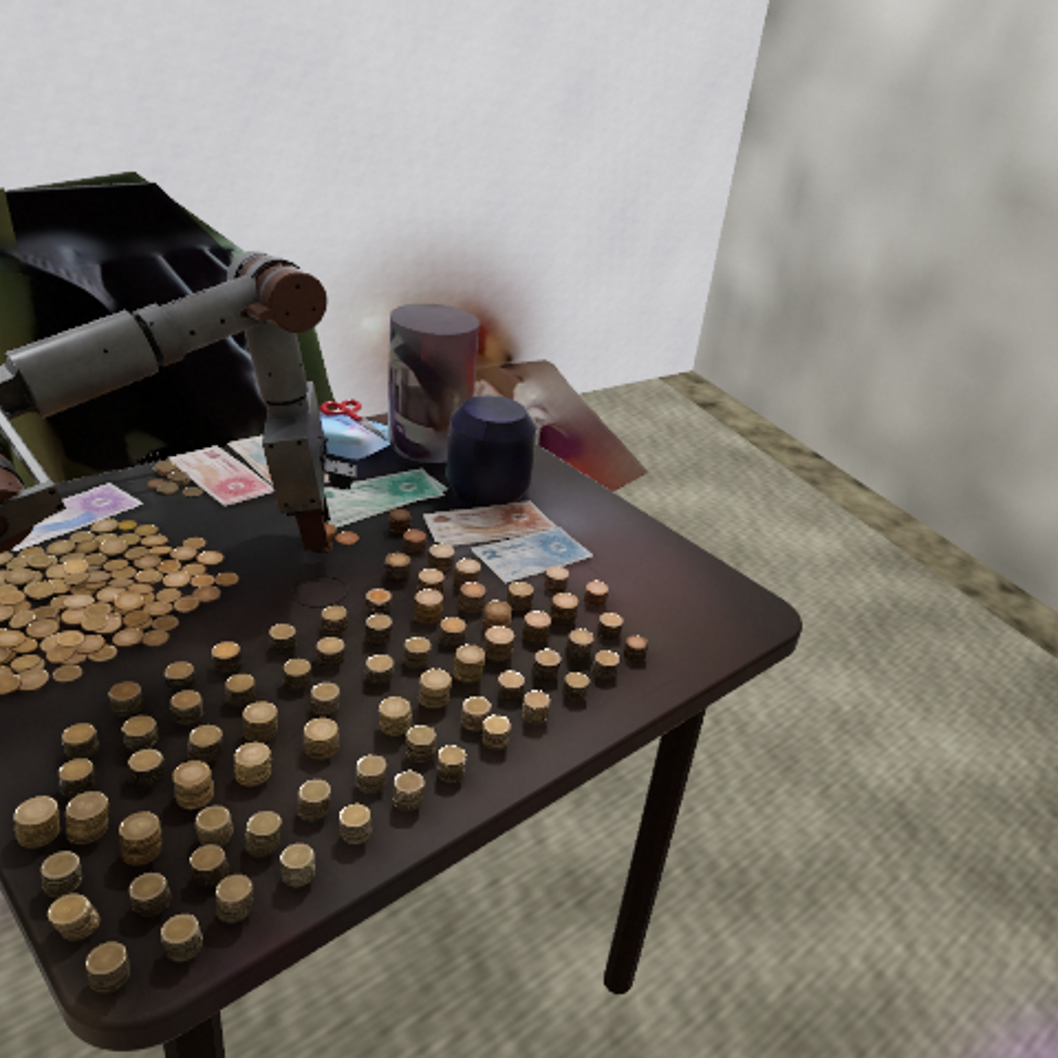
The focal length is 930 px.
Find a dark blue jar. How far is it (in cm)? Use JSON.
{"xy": [497, 452], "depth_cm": 116.1}
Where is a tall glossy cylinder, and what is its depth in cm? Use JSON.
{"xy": [422, 375], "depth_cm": 121.5}
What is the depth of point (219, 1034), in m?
0.805
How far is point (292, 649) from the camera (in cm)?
91.8
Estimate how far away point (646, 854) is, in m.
1.287
